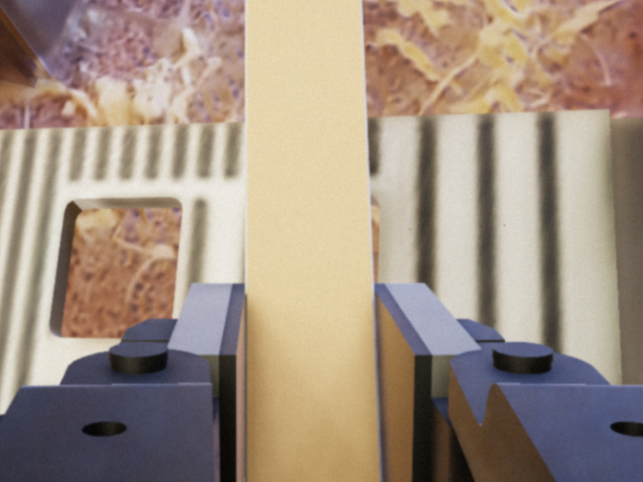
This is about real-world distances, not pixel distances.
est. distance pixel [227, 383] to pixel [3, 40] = 118.4 cm
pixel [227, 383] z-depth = 9.6 cm
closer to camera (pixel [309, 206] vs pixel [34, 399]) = Pixel [34, 399]
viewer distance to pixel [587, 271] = 27.7 cm
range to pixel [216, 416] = 9.2 cm
